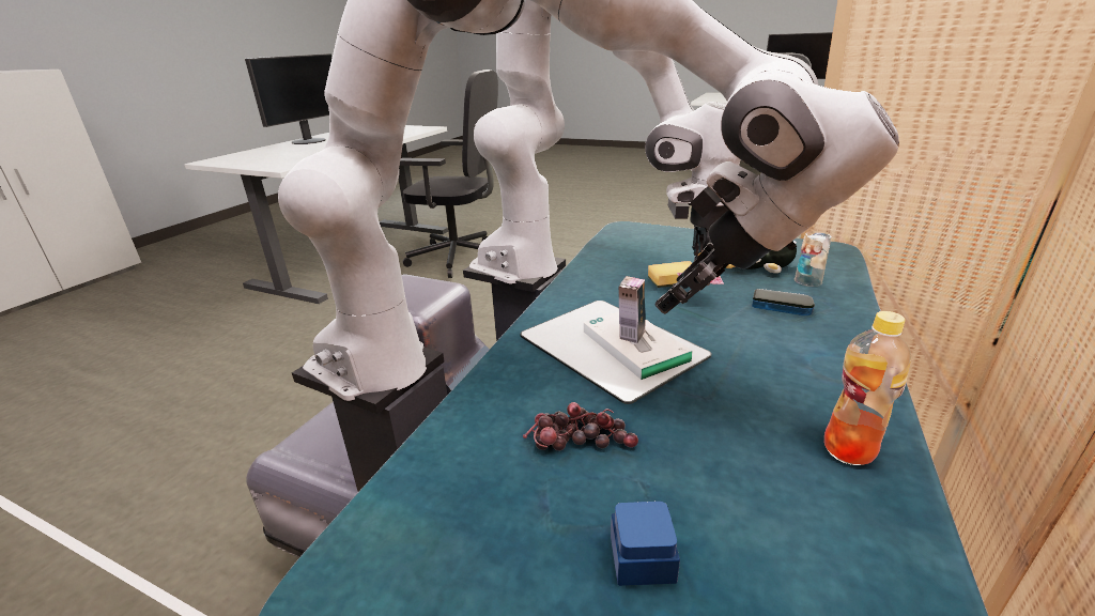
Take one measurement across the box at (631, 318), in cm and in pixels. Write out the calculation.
Actual size ~ 11.8 cm
Endpoints: (631, 277), (632, 342)
Size in pixels = sqrt((632 - 631)**2 + (342 - 277)**2) = 65 px
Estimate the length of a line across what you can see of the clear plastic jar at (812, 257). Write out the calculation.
Actual size ~ 12.5 cm
Endpoints: (807, 286), (818, 232)
Size in pixels = sqrt((818 - 807)**2 + (286 - 232)**2) = 55 px
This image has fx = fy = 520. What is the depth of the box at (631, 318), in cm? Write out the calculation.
Depth = focal length * actual size / size in pixels = 520 * 11.8 / 65 = 94.4 cm
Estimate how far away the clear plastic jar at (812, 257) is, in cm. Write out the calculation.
Depth = focal length * actual size / size in pixels = 520 * 12.5 / 55 = 118.2 cm
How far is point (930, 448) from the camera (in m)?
1.53
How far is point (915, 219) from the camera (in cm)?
132.8
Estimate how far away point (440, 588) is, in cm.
57.1
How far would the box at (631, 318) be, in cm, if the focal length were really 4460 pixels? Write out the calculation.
Depth = focal length * actual size / size in pixels = 4460 * 11.8 / 65 = 809.7 cm
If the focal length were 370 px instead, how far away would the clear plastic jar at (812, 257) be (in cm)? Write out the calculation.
Depth = focal length * actual size / size in pixels = 370 * 12.5 / 55 = 84.1 cm
